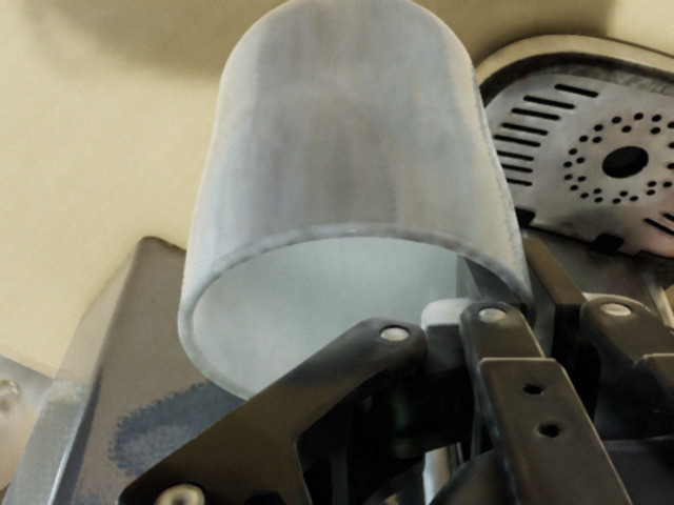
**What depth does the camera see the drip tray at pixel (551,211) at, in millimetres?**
344 millimetres

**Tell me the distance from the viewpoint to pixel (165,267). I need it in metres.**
0.385 metres

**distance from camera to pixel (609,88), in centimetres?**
28.7 centimetres

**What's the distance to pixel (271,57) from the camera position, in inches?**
6.1 inches

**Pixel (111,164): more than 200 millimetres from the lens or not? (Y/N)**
Y

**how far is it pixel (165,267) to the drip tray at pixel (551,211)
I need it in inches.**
8.5 inches

